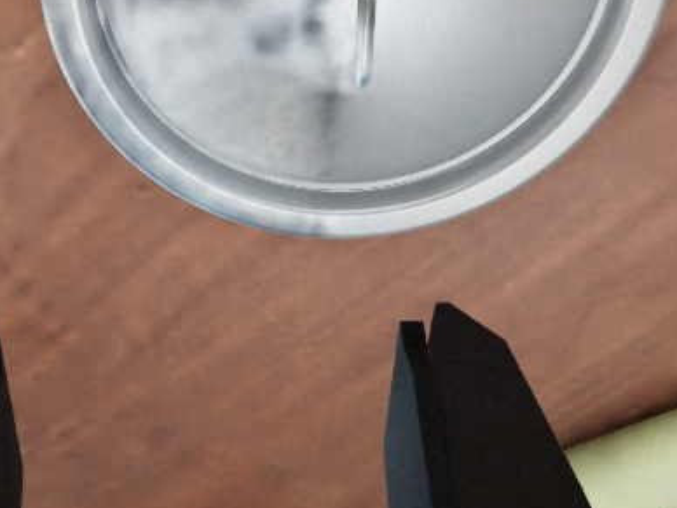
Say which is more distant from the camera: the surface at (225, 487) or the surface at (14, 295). surface at (225, 487)
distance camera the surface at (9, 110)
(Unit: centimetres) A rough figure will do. 21
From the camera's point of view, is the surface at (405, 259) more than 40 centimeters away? no
